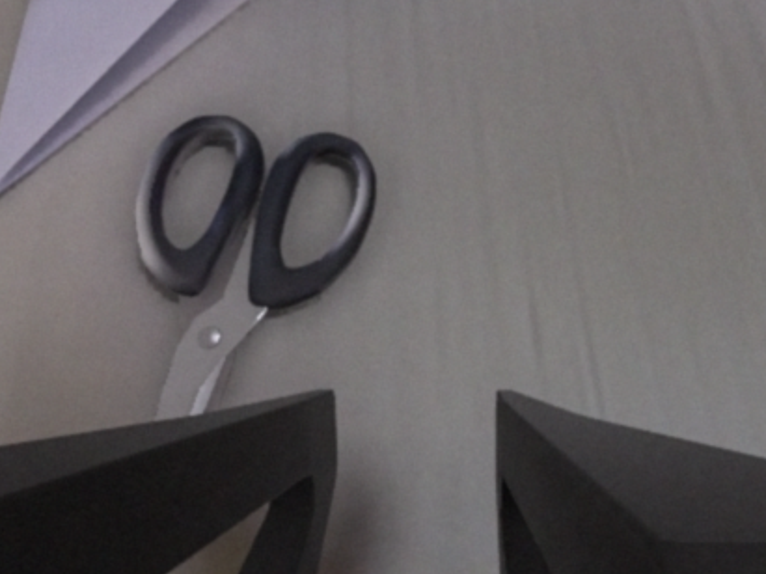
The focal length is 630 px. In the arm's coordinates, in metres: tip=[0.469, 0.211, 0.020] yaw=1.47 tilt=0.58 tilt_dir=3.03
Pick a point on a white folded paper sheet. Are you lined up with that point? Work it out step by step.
White folded paper sheet: pixel (84, 56)
Going straight down, the gripper lands at: (433, 447)
Offset right in the image ≈ -0.103 m
Offset up in the image ≈ 0.107 m
Image right, in the arm's axes = (cos(yaw), sin(yaw)) = (cos(1.47), sin(1.47)) = (0.101, 0.995)
Image up, in the arm's axes = (-sin(yaw), cos(yaw)) = (-0.995, 0.101)
Move = offset right * image right + offset up * image up = -0.103 * (0.101, 0.995) + 0.107 * (-0.995, 0.101) = (-0.117, -0.092) m
Target = tip + move = (0.469, 0.211) + (-0.117, -0.092) = (0.352, 0.119) m
Distance to move = sqrt((-0.117)^2 + (-0.092)^2) = 0.149 m
Lined up (within 0.02 m)? 0.149 >= 0.02, so no
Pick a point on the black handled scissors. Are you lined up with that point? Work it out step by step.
Black handled scissors: pixel (241, 273)
Going straight down, the gripper lands at: (433, 447)
Offset right in the image ≈ -0.050 m
Offset up in the image ≈ 0.042 m
Image right, in the arm's axes = (cos(yaw), sin(yaw)) = (cos(1.47), sin(1.47)) = (0.101, 0.995)
Image up, in the arm's axes = (-sin(yaw), cos(yaw)) = (-0.995, 0.101)
Move = offset right * image right + offset up * image up = -0.050 * (0.101, 0.995) + 0.042 * (-0.995, 0.101) = (-0.047, -0.046) m
Target = tip + move = (0.469, 0.211) + (-0.047, -0.046) = (0.422, 0.165) m
Distance to move = sqrt((-0.047)^2 + (-0.046)^2) = 0.066 m
Lined up (within 0.02 m)? 0.066 >= 0.02, so no
